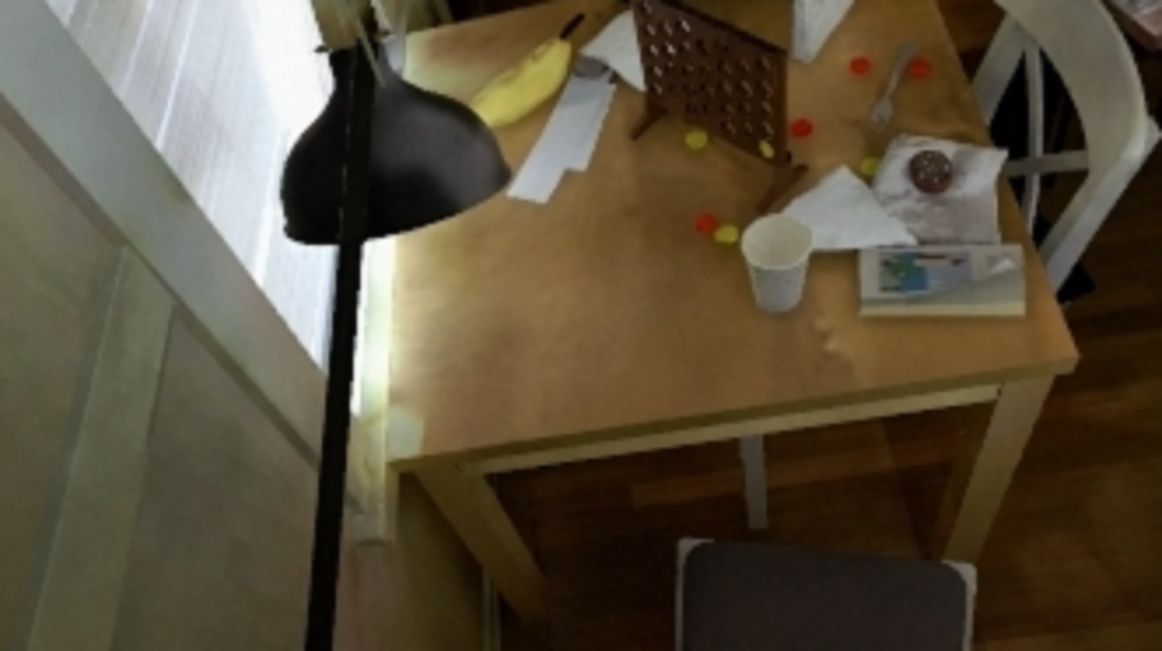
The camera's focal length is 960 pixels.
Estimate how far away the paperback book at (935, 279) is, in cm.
115.5
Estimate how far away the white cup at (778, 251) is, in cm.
123.7
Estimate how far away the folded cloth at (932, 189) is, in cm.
123.6
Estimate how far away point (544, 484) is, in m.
2.10
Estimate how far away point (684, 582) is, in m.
1.42
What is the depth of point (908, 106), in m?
1.42
